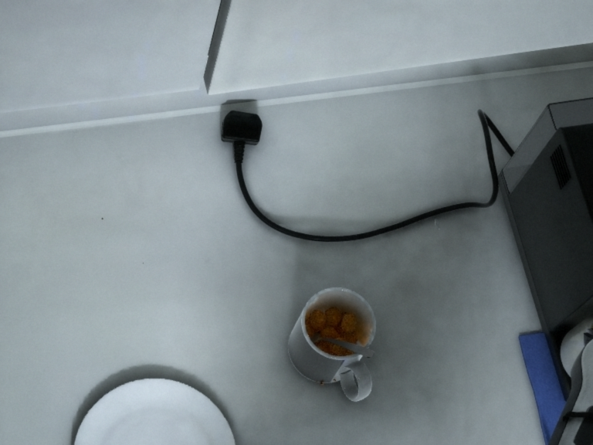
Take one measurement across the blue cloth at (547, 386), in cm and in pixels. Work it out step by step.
Actual size ≈ 3.6 cm
Edge pixels: (532, 390), (559, 383)
Size in pixels = √((559 − 532)² + (390 − 383)²) = 28 px
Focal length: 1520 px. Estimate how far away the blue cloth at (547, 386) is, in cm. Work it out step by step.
Depth = focal length × actual size ÷ size in pixels = 1520 × 3.6 ÷ 28 = 195.4 cm
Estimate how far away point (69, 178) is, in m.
1.879
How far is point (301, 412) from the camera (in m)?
1.815
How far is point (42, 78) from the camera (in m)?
1.160
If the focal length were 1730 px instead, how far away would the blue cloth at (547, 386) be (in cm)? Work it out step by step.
Depth = focal length × actual size ÷ size in pixels = 1730 × 3.6 ÷ 28 = 222.4 cm
